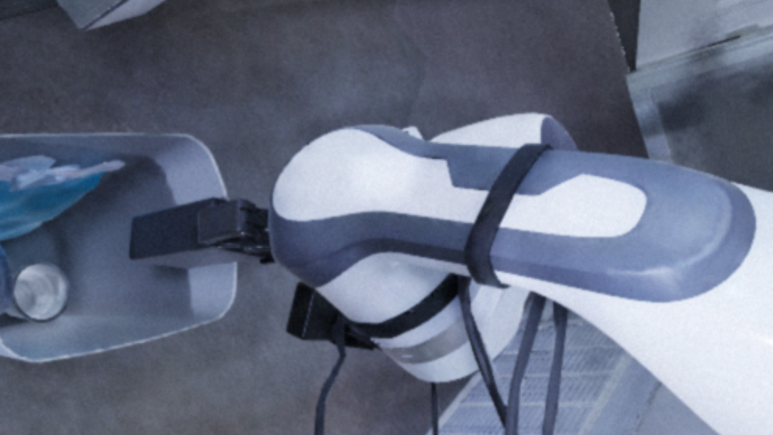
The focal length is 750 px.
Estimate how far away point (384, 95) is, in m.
1.526
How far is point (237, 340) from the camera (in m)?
1.178
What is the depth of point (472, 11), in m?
1.820
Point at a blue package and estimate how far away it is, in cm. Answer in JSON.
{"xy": [16, 194], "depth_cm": 78.1}
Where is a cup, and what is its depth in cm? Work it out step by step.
Location: (45, 279)
Edges: (34, 322), (45, 262)
Apparent span = sqrt((45 - 34)^2 + (322 - 262)^2) = 61 px
Actual span: about 7.4 cm
Distance from the camera = focal length * actual span / apparent span = 750 * 7.4 / 61 = 91.0 cm
